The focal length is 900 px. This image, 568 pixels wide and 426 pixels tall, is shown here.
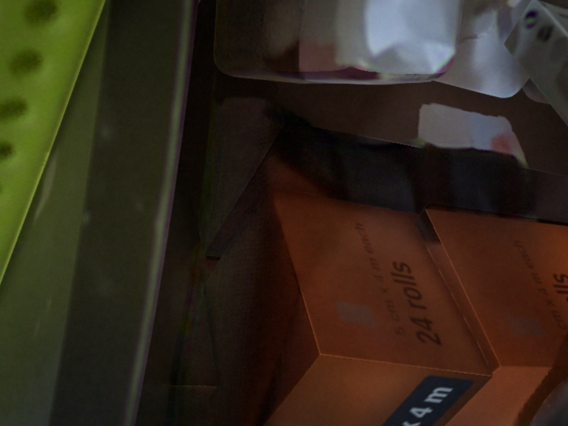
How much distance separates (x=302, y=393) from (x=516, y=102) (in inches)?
7.66

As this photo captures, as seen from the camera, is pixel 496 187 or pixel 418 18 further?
pixel 496 187

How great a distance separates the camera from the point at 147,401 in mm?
371

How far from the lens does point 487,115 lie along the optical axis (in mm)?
413

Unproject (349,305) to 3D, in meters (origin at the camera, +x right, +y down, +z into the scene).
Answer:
(0.024, 0.035, 0.335)

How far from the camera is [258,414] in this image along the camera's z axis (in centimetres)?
33.9

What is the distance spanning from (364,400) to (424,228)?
0.090 m

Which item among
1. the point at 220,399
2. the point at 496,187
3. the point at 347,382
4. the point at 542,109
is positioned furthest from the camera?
the point at 542,109

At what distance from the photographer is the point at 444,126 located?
39.0 centimetres

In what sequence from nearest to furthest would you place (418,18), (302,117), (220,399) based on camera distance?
(418,18) → (302,117) → (220,399)

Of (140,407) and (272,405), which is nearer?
(272,405)

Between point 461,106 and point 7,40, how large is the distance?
0.825ft

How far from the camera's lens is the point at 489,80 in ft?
1.150

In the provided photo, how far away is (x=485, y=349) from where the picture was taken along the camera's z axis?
35.1cm

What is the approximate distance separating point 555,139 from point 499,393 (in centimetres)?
13.4

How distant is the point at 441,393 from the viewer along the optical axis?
34.5cm

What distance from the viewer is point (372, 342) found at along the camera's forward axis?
32.6cm

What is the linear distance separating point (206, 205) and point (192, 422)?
0.313ft

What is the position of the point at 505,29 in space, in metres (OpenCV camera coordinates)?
(0.082, -0.068, 0.332)

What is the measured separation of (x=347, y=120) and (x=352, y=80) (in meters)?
0.099

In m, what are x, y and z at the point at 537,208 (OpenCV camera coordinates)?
(0.120, -0.002, 0.424)

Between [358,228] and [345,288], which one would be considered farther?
[358,228]

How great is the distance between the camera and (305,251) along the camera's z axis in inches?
13.66
